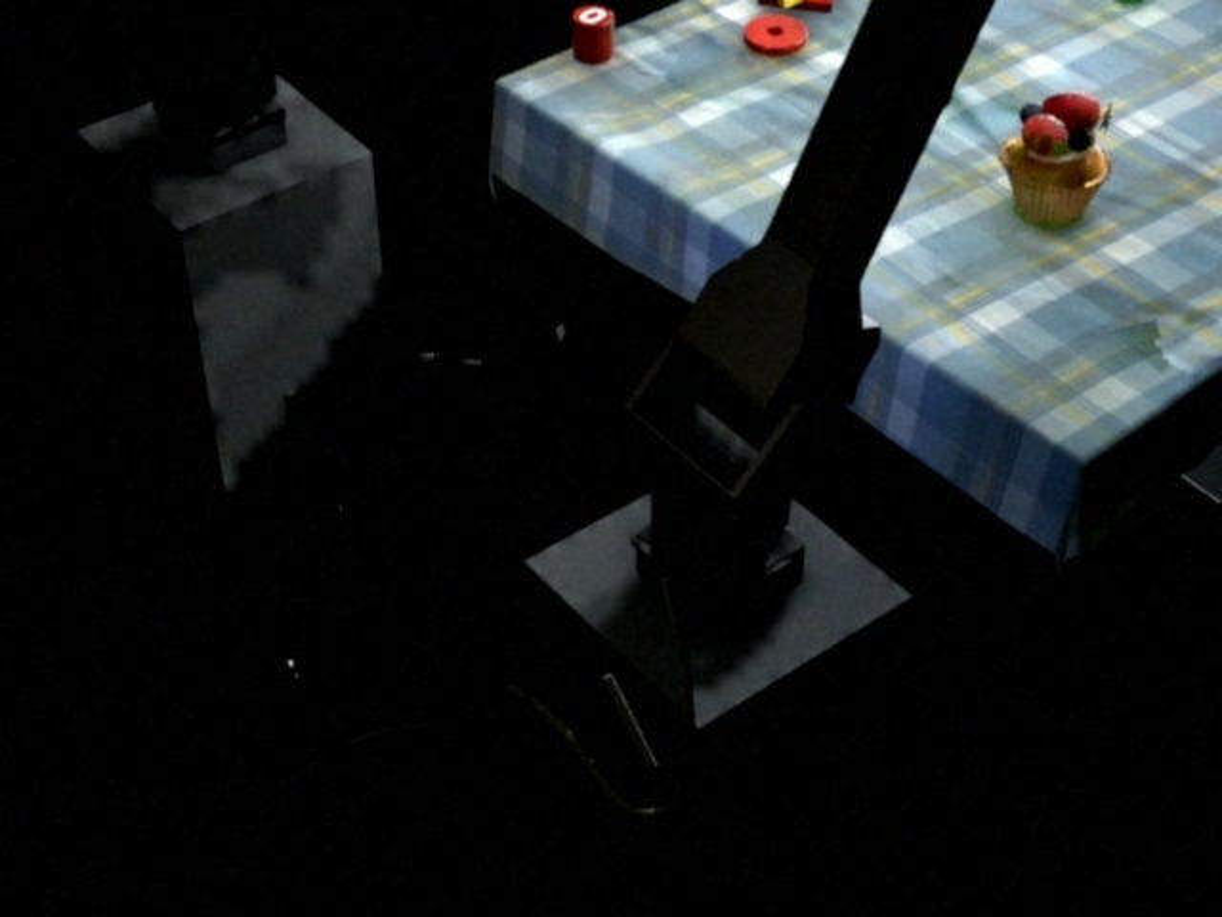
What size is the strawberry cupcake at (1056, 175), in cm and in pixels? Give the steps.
Real size ≈ 7.5 cm
Edges: (1042, 101), (1066, 221)
Apparent size = √((1066 - 1042)² + (221 - 101)²) = 122 px
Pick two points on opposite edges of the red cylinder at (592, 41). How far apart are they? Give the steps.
Real size ≈ 3.9 cm
Edges: (592, 6), (592, 64)
Apparent size = 64 - 6 = 58 px
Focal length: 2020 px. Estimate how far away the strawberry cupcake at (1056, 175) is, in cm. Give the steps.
Depth = focal length × real size / apparent size = 2020 × 7.5 / 122 = 124.2 cm
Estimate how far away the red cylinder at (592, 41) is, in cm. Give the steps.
Depth = focal length × real size / apparent size = 2020 × 3.9 / 58 = 135.8 cm
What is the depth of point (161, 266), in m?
1.302
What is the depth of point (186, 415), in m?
1.394
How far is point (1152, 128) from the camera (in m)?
1.328
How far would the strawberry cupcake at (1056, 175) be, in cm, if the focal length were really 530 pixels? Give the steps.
Depth = focal length × real size / apparent size = 530 × 7.5 / 122 = 32.6 cm
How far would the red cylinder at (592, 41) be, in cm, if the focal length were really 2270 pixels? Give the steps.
Depth = focal length × real size / apparent size = 2270 × 3.9 / 58 = 152.6 cm
